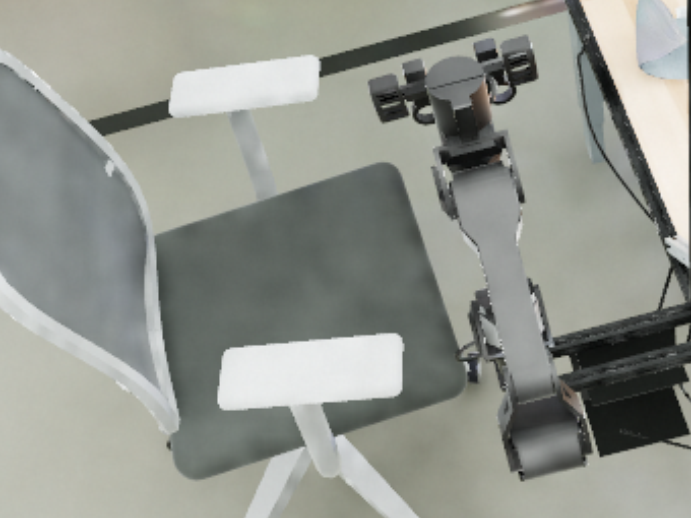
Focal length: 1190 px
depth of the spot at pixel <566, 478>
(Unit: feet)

7.6 ft.

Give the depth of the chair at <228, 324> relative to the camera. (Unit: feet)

6.6 ft.

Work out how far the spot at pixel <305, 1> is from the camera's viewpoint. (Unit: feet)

10.8 ft.

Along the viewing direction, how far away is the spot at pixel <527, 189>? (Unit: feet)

9.0 ft.

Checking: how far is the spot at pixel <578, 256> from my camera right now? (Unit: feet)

8.6 ft.

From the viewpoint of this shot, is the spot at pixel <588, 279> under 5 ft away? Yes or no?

No.

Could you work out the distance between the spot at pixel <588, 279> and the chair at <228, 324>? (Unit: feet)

3.0 ft.

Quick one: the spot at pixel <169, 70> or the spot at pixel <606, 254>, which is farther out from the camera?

The spot at pixel <169, 70>.

